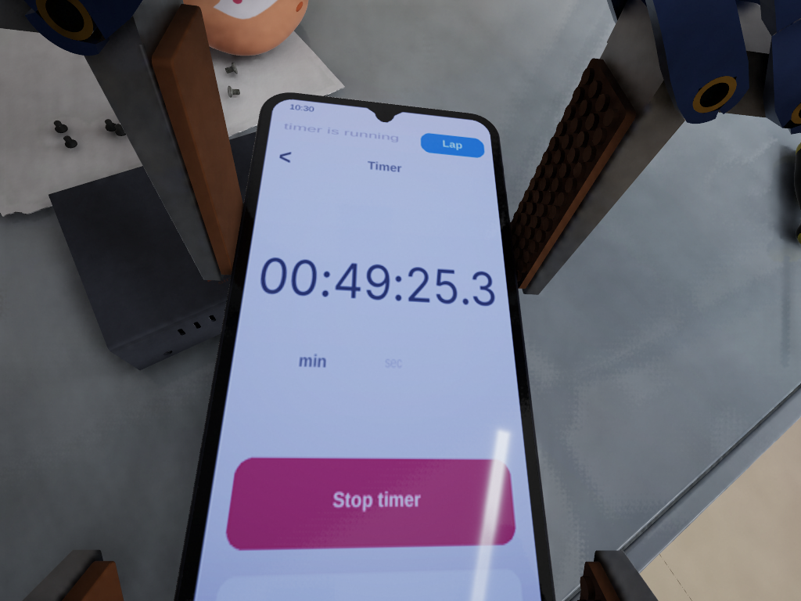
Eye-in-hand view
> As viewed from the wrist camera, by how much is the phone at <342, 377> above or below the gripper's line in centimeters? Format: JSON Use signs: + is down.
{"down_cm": -2.5}
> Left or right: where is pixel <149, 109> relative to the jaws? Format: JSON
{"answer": "left"}
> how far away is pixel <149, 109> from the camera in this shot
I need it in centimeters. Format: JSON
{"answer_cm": 6.9}
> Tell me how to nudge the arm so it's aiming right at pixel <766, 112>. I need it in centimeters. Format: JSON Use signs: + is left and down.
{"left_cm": -7.2, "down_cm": -8.0}
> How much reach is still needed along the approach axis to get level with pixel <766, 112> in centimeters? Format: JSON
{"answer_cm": 1.2}
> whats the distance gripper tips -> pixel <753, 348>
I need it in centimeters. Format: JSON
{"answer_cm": 23.1}
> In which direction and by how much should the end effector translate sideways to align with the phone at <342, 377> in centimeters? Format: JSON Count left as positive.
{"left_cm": 0.5}
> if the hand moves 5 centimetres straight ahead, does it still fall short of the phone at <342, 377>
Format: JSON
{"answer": false}
